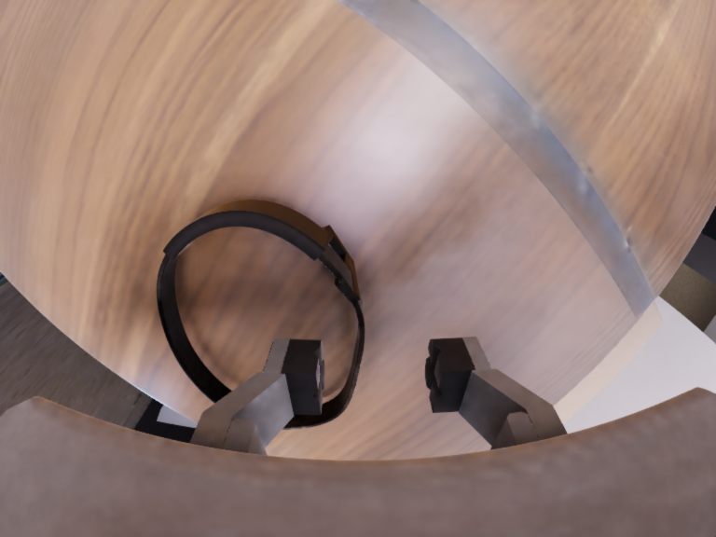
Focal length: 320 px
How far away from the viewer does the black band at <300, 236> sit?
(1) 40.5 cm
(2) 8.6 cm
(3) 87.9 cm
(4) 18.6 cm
(2) 8.6 cm
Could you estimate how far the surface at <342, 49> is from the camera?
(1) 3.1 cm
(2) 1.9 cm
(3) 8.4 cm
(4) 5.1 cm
(3) 8.4 cm
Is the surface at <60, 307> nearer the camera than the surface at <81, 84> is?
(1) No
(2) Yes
(1) No
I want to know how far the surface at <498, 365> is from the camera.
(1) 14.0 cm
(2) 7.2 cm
(1) 14.0 cm
